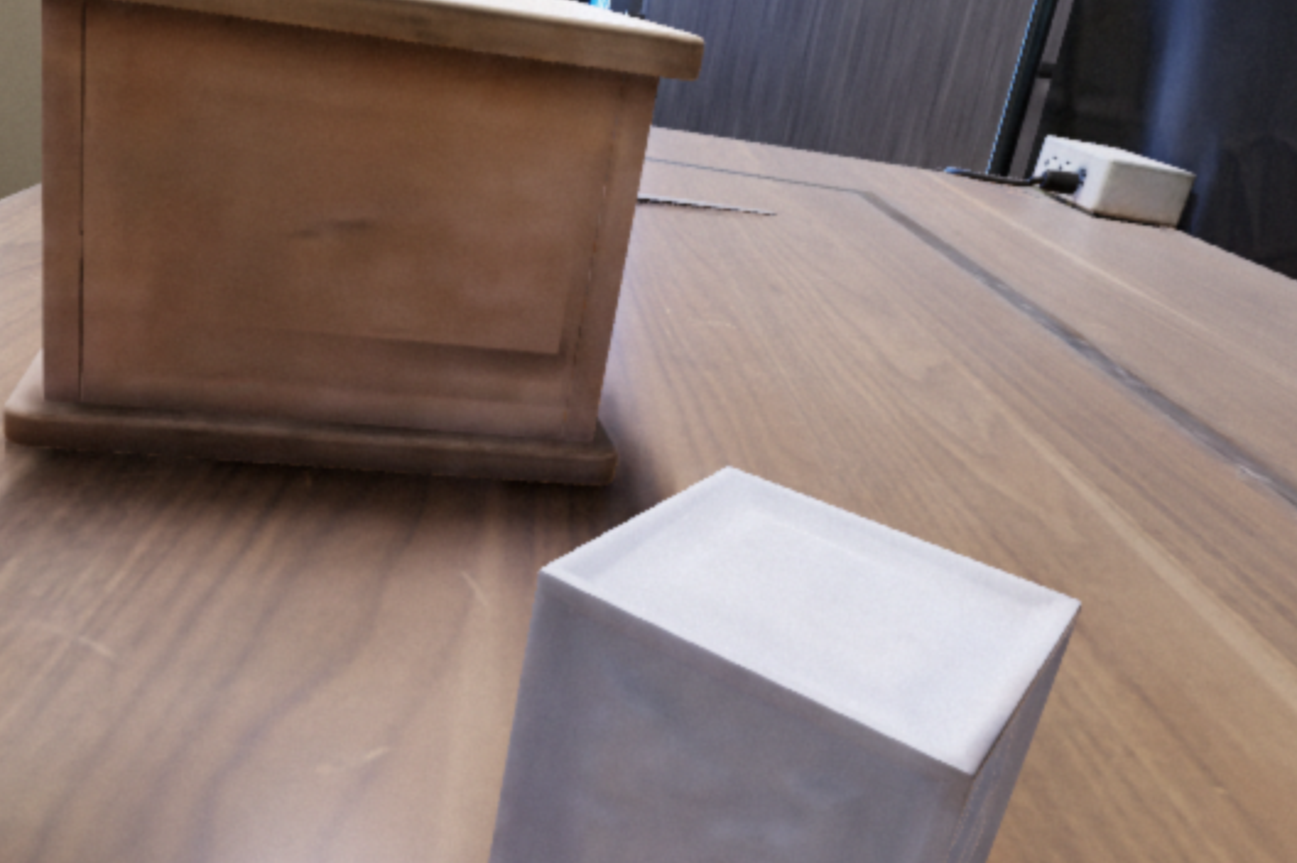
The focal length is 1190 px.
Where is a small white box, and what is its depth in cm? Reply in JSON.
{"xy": [844, 739], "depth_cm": 12.7}
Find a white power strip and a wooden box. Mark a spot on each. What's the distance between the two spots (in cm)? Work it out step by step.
White power strip: pixel (1133, 187), depth ≈ 93.1 cm
Wooden box: pixel (474, 231), depth ≈ 28.0 cm
Gap across the image ≈ 51.6 cm
Depth gap = 93.1 - 28.0 = 65.1 cm
Straight-line distance = √(gap across the image² + depth gap²) = √(51.6² + 65.1²) = 83.1 cm
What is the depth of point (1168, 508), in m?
0.352
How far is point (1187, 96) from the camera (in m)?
0.957
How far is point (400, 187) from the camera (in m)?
0.273
